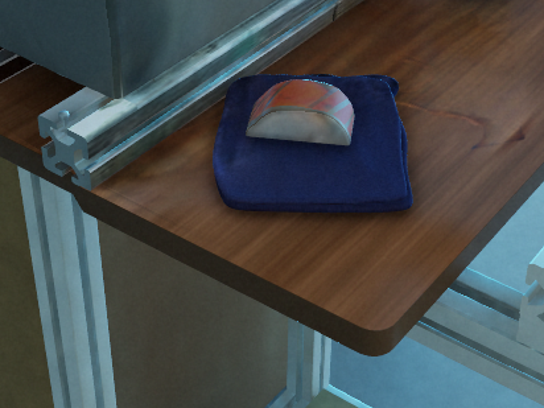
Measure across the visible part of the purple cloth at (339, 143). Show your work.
True size ≈ 12.0 cm
Endpoints: (213, 143), (408, 143)
Size in the image = 408 − 213 = 195 px
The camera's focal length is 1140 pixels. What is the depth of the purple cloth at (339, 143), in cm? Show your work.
Distance from the camera = focal length × true size / size in the image = 1140 × 12.0 / 195 = 70.2 cm
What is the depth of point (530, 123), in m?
0.74
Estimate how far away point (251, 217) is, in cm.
65.5
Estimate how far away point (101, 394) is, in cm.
95.4
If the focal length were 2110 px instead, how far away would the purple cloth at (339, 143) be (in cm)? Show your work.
Distance from the camera = focal length × true size / size in the image = 2110 × 12.0 / 195 = 129.8 cm
